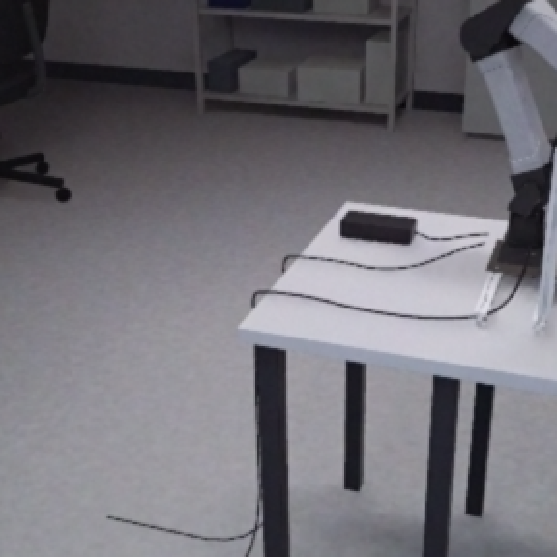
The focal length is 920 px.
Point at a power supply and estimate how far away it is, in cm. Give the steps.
Location: (360, 219)
Edges: (340, 223), (416, 232)
Size in pixels = √((416 - 340)² + (232 - 223)²) = 77 px
True size ≈ 13.4 cm
Distance from the camera = focal length · true size / size in pixels = 920 · 13.4 / 77 = 160.1 cm
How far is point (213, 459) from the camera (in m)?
2.133
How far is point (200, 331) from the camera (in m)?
2.678
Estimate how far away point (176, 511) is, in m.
1.968
